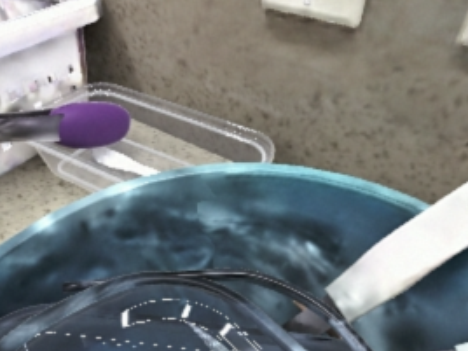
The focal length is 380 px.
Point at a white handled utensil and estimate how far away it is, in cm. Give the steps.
Location: (402, 255)
Edges: (403, 225), (432, 269)
Size in the image = √((432 - 403)² + (269 - 225)²) = 53 px
Actual size ≈ 2.2 cm
Distance from the camera = focal length × actual size / size in the image = 380 × 2.2 / 53 = 15.8 cm
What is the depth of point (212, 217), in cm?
20.8
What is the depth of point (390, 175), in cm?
28.8
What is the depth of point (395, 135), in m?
0.27
